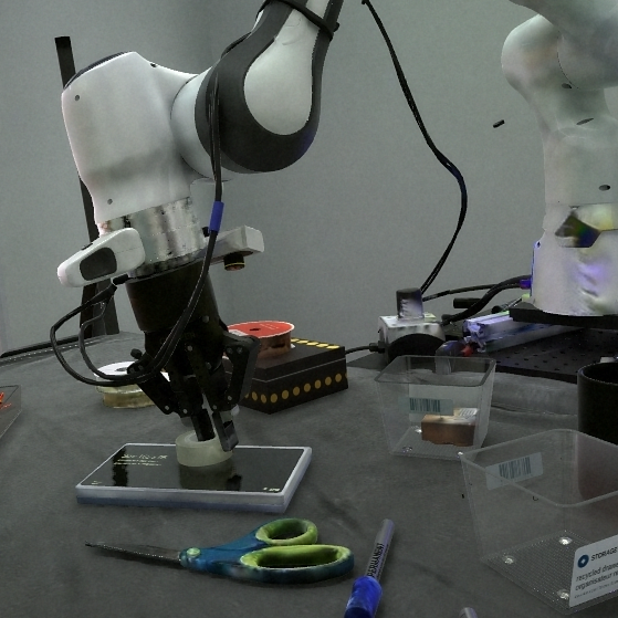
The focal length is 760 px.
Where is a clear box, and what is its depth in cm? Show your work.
Location: (449, 409)
Edge pixels: (378, 400), (489, 410)
Size in pixels = sqrt((489 - 378)**2 + (410 - 400)**2) = 111 px
Actual size ~ 11.0 cm
Distance from the camera = focal length * actual size / size in pixels = 760 * 11.0 / 111 = 75.3 cm
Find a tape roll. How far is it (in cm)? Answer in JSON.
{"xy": [211, 451], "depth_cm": 69.5}
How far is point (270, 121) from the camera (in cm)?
58.7
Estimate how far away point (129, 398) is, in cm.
95.8
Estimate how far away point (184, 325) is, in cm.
59.2
